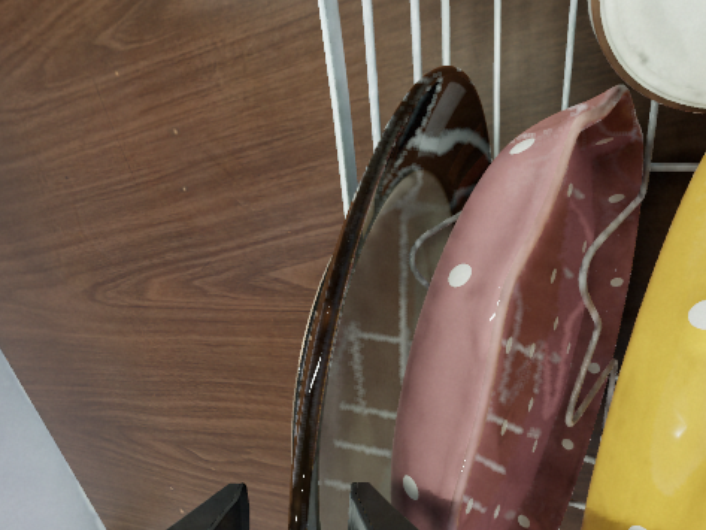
Q: Which one is less deep in the scene, the spot at pixel (48, 484) or the white wire dish rack seen at (348, 187)? Answer in a sentence.
A: Of the spot at pixel (48, 484) and the white wire dish rack seen at (348, 187), the lower depth value goes to the white wire dish rack seen at (348, 187).
Q: I'd like the distance from the camera to the spot at pixel (297, 474). [cm] Answer in a sentence.
A: The spot at pixel (297, 474) lies at roughly 9.7 cm from the camera.
Q: Kindly provide the distance between the white wire dish rack seen at (348, 187) and the spot at pixel (85, 161). [cm] Answer in a sentence.
A: The real-world distance between the white wire dish rack seen at (348, 187) and the spot at pixel (85, 161) is approximately 32.0 cm.
